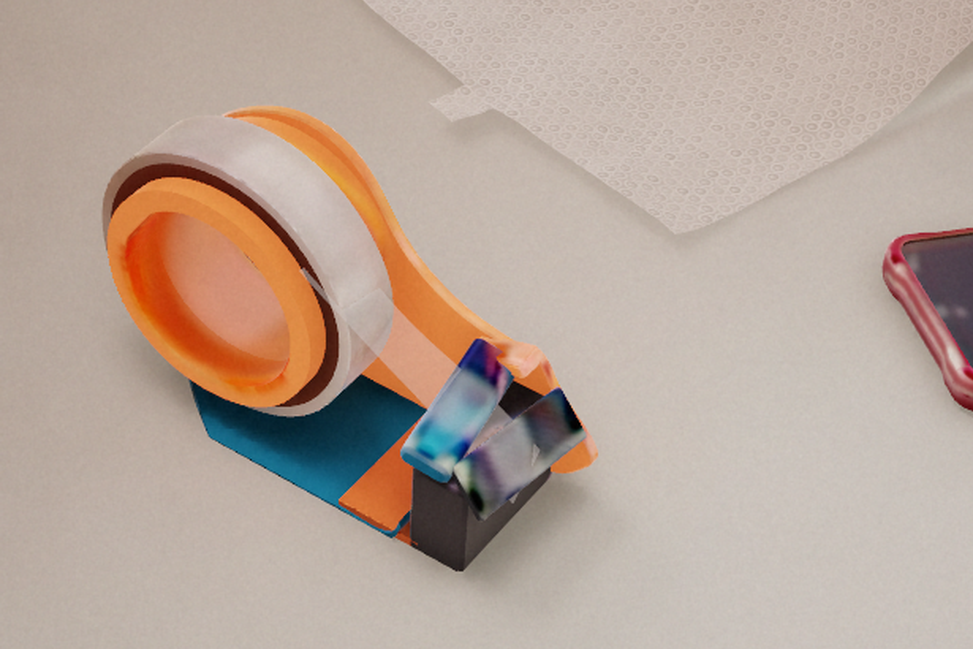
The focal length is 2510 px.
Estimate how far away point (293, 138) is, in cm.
75.0
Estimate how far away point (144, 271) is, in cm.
77.3
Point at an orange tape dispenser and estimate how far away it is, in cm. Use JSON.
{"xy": [399, 434], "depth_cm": 78.9}
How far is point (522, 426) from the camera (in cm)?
74.3
